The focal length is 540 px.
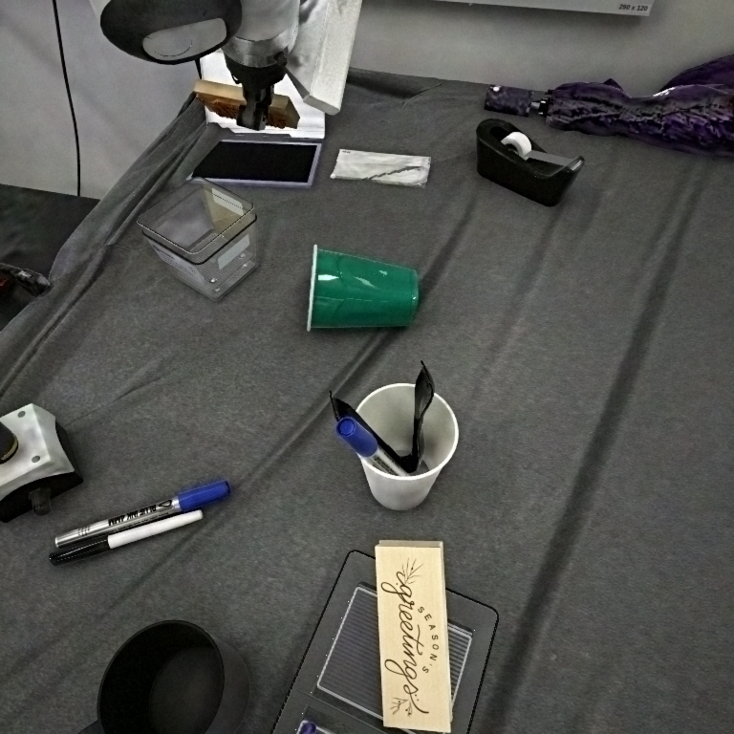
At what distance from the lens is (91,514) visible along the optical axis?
0.526 metres

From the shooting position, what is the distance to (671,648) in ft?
1.469

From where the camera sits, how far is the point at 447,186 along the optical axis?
0.787 meters

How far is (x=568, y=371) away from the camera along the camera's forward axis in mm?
606

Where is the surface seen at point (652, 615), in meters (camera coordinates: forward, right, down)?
(0.463, 0.244, 0.213)

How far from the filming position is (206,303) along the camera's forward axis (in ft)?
2.220

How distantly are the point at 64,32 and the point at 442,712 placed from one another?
4.187 feet

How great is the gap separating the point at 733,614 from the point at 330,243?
58.9 centimetres

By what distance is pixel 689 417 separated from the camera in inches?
22.43

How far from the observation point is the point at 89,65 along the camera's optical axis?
108.7cm

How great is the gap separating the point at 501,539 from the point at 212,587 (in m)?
0.267

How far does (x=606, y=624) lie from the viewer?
461 millimetres

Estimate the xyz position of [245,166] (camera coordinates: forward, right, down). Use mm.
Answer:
(817, -184, -303)

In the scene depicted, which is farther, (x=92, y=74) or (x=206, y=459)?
(x=92, y=74)

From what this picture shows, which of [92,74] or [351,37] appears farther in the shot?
[92,74]

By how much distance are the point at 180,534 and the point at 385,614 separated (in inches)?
8.63

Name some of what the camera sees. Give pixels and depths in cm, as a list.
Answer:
- purple umbrella (674,118): 78.0 cm
- clear holder (218,271): 63.8 cm
- clear square container (203,211): 69.3 cm
- green cup (364,299): 58.9 cm

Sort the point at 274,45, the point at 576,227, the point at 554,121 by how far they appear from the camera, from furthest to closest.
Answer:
the point at 554,121, the point at 576,227, the point at 274,45
